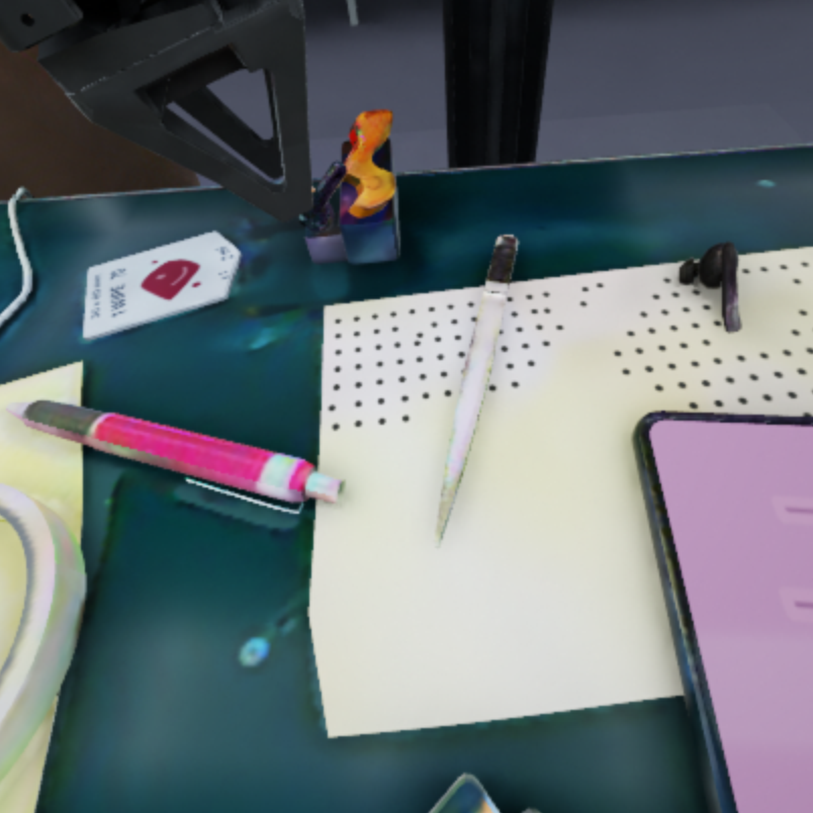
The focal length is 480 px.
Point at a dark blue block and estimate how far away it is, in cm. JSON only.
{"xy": [369, 185], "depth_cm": 20.8}
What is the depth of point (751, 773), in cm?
9.9
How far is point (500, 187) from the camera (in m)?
0.25
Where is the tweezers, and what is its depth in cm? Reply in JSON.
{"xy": [468, 403], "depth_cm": 16.3}
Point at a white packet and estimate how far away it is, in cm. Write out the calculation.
Pixel: (130, 286)
Endpoints: (85, 305), (240, 258)
Apparent size = sqrt((240 - 85)^2 + (305 - 258)^2) = 162 px
Actual size: about 7.3 cm
Depth = focal length * actual size / apparent size = 480 * 7.3 / 162 = 21.6 cm
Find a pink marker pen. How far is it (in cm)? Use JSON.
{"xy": [100, 431], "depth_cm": 16.4}
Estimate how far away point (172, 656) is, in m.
0.13
